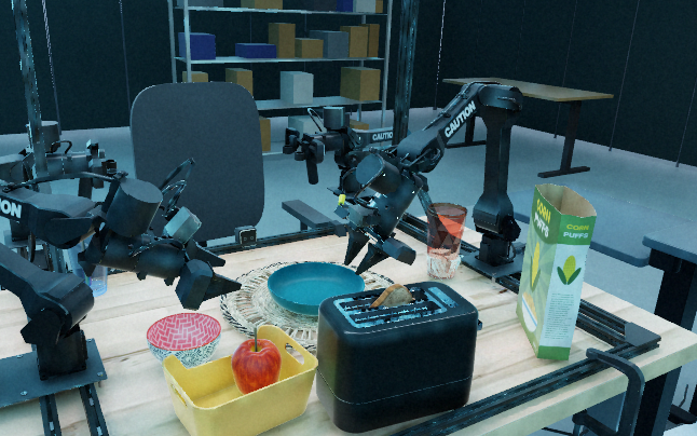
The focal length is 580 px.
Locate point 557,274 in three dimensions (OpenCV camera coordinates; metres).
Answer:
(0.341, 0.093, 0.955)

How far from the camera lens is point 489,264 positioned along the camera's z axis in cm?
132.5

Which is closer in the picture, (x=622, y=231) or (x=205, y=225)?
(x=622, y=231)

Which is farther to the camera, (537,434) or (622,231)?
(537,434)

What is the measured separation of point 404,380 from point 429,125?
0.506 meters

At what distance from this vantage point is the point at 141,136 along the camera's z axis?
1900 mm

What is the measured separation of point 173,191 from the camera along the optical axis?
198.3 cm

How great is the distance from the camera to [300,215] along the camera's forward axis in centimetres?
199.6

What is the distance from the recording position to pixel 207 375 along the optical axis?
0.865 m

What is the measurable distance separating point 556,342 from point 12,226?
3.943 feet

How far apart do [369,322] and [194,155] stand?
139.4cm

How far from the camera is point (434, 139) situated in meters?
1.061

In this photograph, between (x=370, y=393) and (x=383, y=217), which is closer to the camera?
(x=370, y=393)

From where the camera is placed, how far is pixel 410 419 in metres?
0.826

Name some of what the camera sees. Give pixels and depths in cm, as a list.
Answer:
- cereal box (543, 271): 99.3 cm
- yellow basket (207, 391): 86.9 cm
- orange red cup (450, 219): 123.4 cm
- red apple (249, 376): 82.7 cm
- black toaster (402, 382): 79.7 cm

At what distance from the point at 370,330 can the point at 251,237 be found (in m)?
0.703

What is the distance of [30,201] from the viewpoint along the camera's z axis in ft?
2.539

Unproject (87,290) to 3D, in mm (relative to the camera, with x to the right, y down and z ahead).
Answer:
(-393, 110, 859)
